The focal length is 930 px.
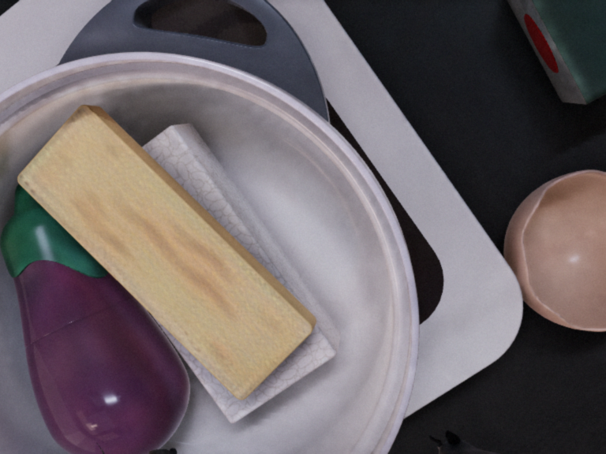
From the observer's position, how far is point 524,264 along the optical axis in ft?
0.795

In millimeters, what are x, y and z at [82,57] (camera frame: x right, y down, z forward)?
(-48, -37, 199)

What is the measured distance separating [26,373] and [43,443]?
2.3 cm

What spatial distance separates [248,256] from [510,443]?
119mm

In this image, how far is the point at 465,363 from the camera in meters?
0.251

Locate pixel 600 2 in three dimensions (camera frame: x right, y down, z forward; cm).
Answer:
(7.3, -5.5, 23.0)

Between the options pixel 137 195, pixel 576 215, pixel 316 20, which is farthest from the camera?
pixel 576 215

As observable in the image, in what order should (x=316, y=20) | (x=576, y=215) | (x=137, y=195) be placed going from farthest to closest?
(x=576, y=215)
(x=316, y=20)
(x=137, y=195)

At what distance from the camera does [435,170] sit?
0.801 ft

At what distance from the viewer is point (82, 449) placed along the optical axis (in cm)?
22.1

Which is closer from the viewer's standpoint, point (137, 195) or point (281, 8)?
point (137, 195)

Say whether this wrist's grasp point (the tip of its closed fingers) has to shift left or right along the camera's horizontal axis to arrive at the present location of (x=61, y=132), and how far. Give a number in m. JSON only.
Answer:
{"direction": "left", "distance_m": 0.057}

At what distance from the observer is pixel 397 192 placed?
0.246 metres

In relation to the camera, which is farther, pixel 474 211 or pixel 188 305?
pixel 474 211

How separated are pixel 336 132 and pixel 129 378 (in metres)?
0.079

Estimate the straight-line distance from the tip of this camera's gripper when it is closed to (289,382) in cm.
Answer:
8.4

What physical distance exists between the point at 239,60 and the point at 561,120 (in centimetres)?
11.6

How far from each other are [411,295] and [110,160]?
0.252 ft

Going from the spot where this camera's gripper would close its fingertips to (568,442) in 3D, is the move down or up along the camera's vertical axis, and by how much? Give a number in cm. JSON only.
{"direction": "down", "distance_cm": 2.9}

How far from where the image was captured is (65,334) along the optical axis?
222 mm

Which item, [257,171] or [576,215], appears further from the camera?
[576,215]

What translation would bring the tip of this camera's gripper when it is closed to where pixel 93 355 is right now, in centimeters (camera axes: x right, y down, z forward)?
(-5.1, -0.6, 7.5)

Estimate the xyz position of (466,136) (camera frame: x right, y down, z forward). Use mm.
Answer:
(48, -27, 275)

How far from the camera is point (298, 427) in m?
0.251

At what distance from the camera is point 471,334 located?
0.250m

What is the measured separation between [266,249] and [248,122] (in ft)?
0.120

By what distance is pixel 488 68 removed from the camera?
271 millimetres
